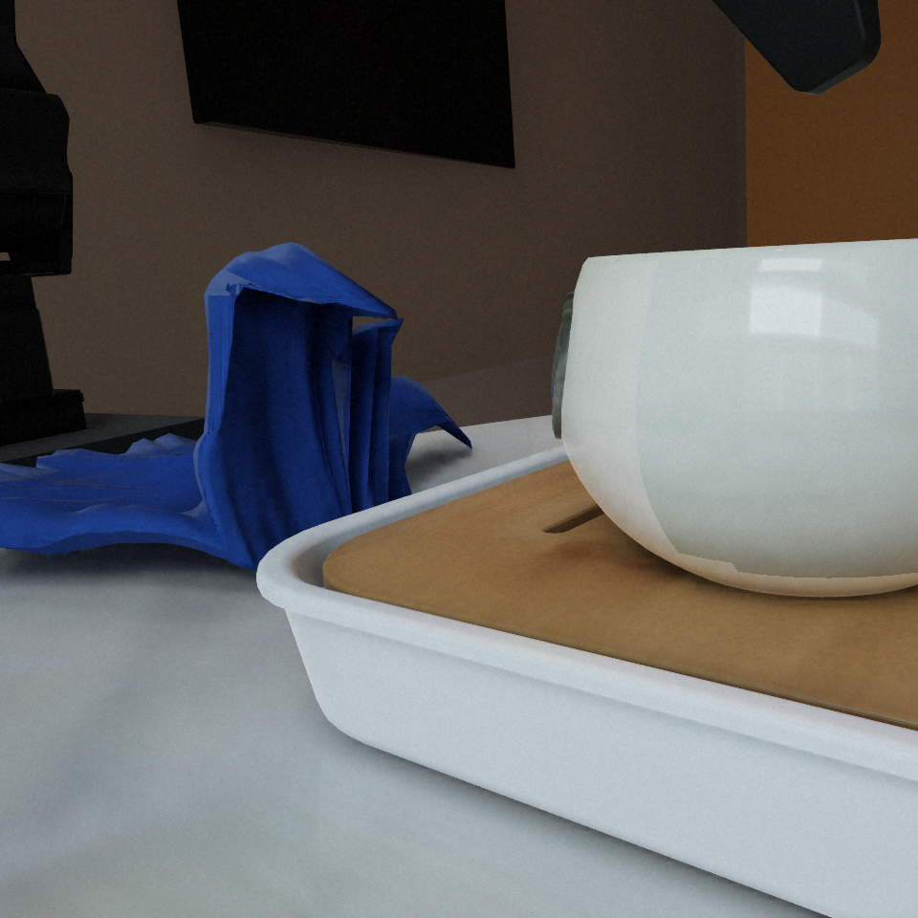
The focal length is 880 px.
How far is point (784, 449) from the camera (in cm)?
8.6
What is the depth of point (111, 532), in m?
0.173
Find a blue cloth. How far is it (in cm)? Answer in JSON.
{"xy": [273, 361], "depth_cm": 18.5}
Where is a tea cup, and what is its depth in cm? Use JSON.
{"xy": [881, 436], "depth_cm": 8.4}
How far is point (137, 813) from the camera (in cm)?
10.9
